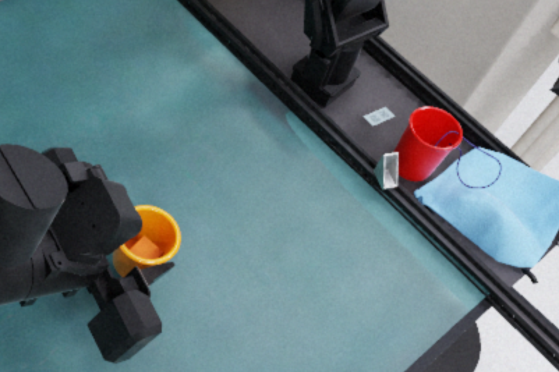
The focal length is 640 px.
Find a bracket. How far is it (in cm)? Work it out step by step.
Position in the image: (386, 167)
Opposite edges: (386, 155), (386, 189)
Apparent size = 189 - 155 = 34 px
Physical size ≈ 3.9 cm
Depth = focal length × physical size / apparent size = 640 × 3.9 / 34 = 73.4 cm
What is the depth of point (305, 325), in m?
0.653
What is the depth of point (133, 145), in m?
0.732
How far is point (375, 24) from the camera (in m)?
0.737
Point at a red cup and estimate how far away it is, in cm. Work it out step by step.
Position in the image: (414, 155)
Opposite edges: (409, 180), (444, 110)
Apparent size = √((444 - 409)² + (180 - 110)²) = 78 px
Physical size ≈ 8.7 cm
Depth = focal length × physical size / apparent size = 640 × 8.7 / 78 = 71.4 cm
